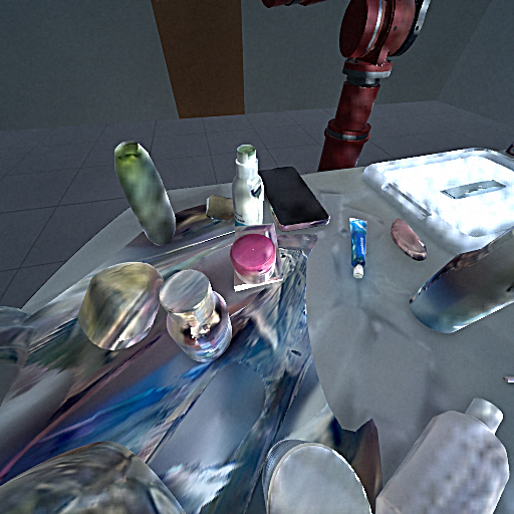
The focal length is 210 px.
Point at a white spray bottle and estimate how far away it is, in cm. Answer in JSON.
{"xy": [250, 207], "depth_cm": 25.1}
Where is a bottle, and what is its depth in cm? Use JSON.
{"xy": [478, 287], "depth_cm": 15.7}
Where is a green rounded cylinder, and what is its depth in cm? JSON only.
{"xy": [137, 166], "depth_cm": 20.6}
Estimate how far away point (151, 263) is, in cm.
25.6
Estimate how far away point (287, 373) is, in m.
0.178
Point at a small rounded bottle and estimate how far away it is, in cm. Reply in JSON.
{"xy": [207, 319], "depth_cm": 14.4}
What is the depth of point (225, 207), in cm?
32.7
